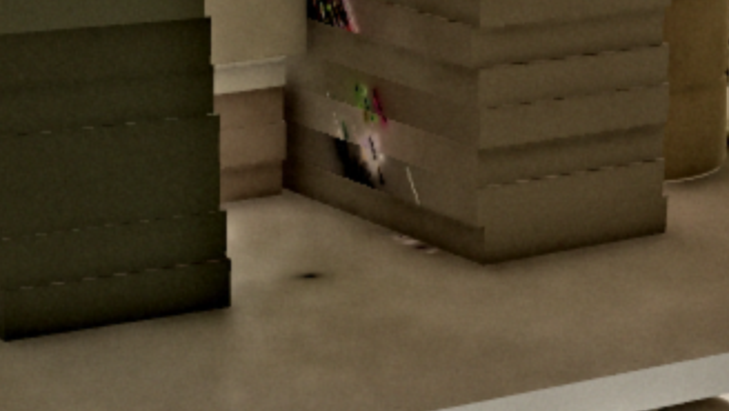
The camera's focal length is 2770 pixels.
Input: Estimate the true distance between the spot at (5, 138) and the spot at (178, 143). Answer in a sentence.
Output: Between the spot at (5, 138) and the spot at (178, 143), the distance is 8 cm.
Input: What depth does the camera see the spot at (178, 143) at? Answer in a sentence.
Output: From the viewpoint of this photo, the spot at (178, 143) is 116 cm away.
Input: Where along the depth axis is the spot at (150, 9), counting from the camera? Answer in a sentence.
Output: From the lens, the spot at (150, 9) is about 114 cm away.
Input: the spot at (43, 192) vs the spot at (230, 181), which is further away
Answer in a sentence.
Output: When the spot at (43, 192) and the spot at (230, 181) are compared by camera distance, the farther is the spot at (230, 181).
